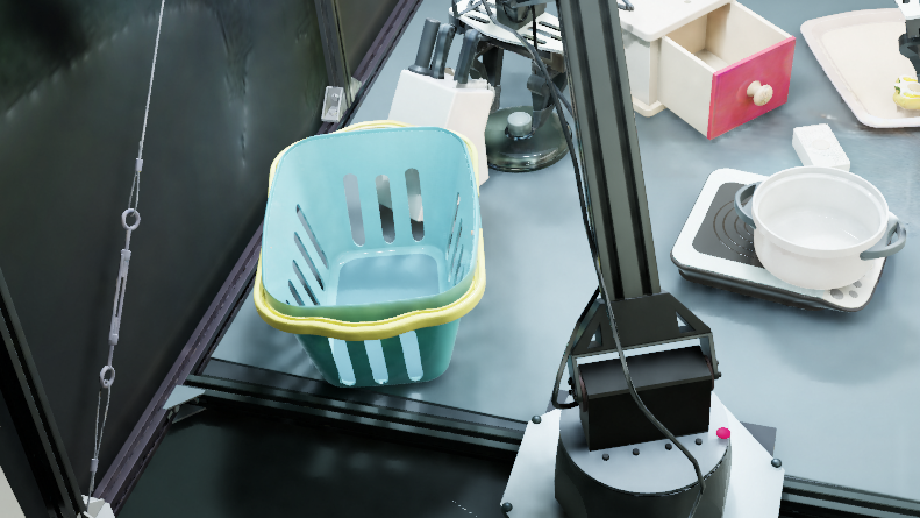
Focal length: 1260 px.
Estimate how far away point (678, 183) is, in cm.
130.4
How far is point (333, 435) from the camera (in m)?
1.084
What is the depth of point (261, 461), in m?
1.069
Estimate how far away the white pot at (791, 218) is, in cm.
111.5
